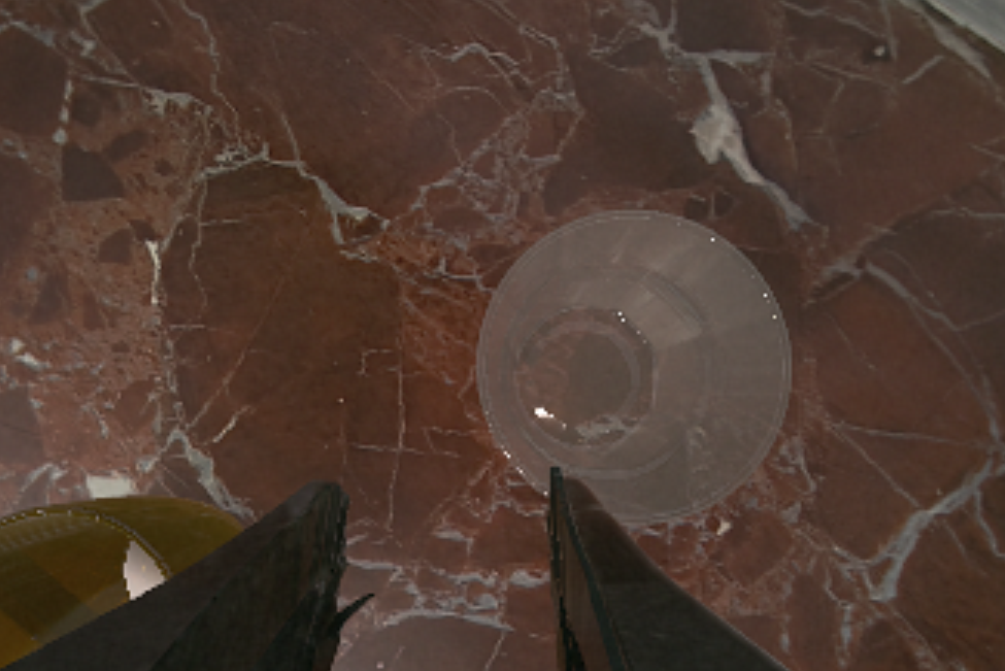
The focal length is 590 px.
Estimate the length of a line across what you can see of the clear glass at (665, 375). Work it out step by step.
True span: about 8.3 cm
Edge pixels: (486, 311), (782, 417)
Span in pixels = sqrt((782 - 486)^2 + (417 - 311)^2) = 314 px
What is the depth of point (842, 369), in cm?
24.8
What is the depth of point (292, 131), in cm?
25.0
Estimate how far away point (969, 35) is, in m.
0.26
